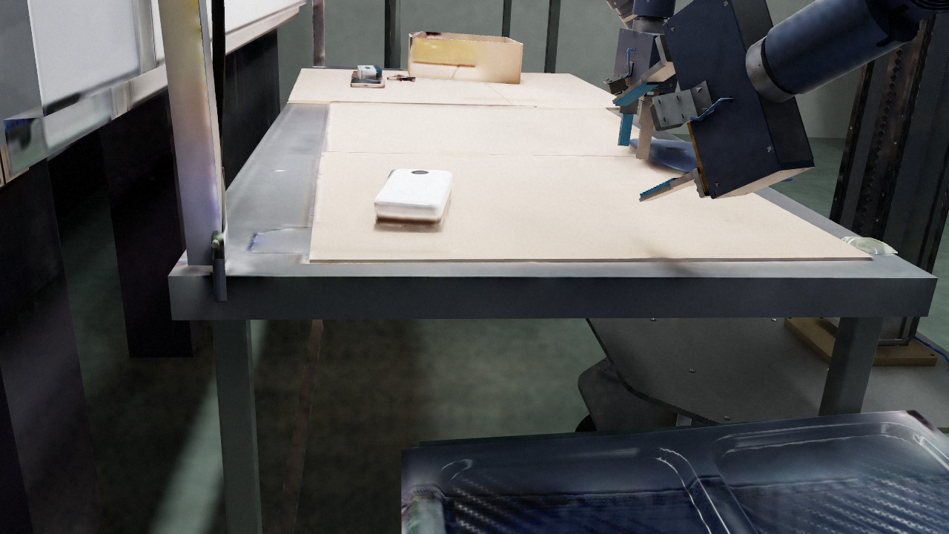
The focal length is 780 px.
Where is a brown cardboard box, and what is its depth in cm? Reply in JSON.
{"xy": [469, 61], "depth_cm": 190.8}
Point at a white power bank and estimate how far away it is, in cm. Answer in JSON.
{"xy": [430, 191], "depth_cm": 82.6}
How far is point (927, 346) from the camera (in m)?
1.35
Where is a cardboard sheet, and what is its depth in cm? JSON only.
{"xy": [437, 92], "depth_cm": 171.4}
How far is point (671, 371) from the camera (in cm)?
121.7
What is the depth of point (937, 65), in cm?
111.6
